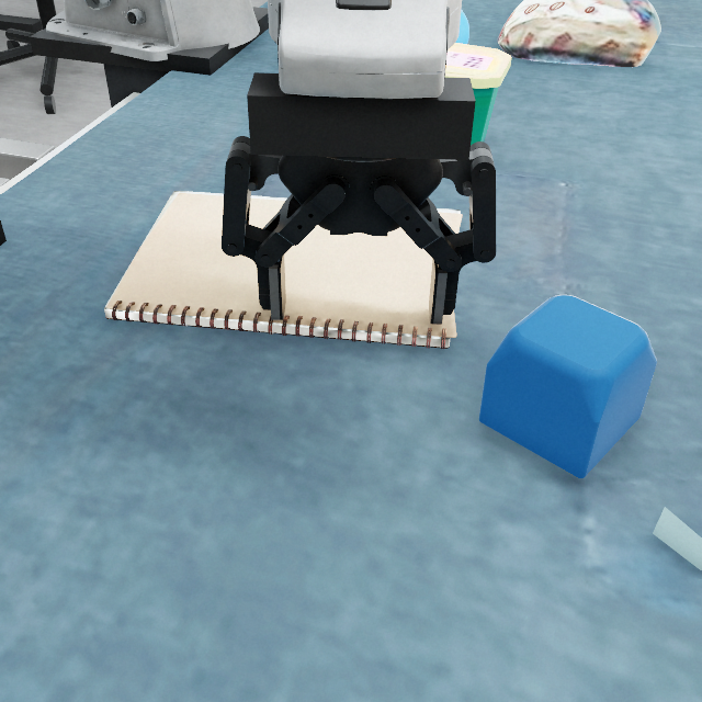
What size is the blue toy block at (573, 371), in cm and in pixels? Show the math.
Actual size: about 7.8 cm
Endpoints: (529, 449), (608, 311)
Apparent size = sqrt((608 - 529)^2 + (449 - 311)^2) = 159 px
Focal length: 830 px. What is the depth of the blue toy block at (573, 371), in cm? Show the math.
Depth = focal length * actual size / apparent size = 830 * 7.8 / 159 = 40.7 cm
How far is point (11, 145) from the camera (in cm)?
76.8
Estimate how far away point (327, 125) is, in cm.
33.2
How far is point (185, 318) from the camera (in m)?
0.490
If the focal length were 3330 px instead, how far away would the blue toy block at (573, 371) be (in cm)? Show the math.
Depth = focal length * actual size / apparent size = 3330 * 7.8 / 159 = 163.4 cm
